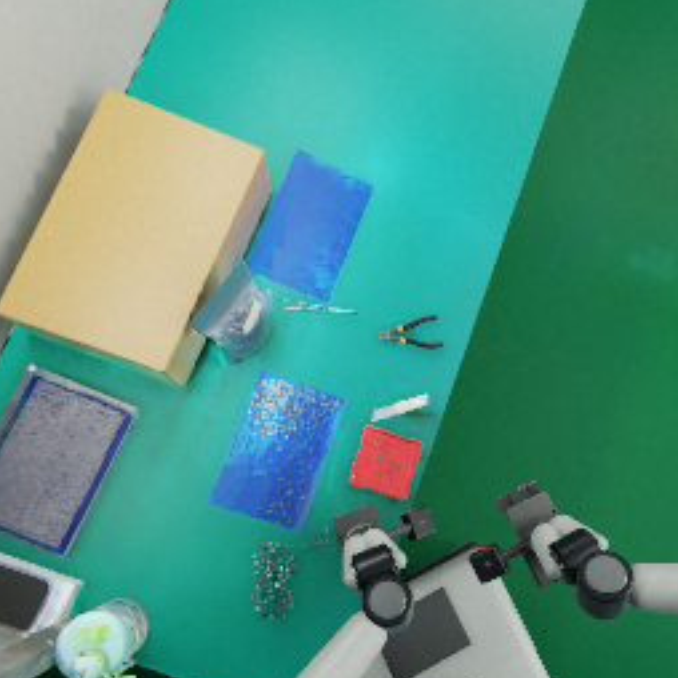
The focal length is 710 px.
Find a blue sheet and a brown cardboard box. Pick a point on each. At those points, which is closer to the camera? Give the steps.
Blue sheet: pixel (244, 476), depth: about 114.8 cm
Brown cardboard box: pixel (140, 270), depth: about 102.9 cm
Compare the depths: 102.9 < 114.8
Closer to the camera: brown cardboard box
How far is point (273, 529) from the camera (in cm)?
114.2
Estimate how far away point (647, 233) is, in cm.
214.4
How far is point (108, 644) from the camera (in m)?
0.934
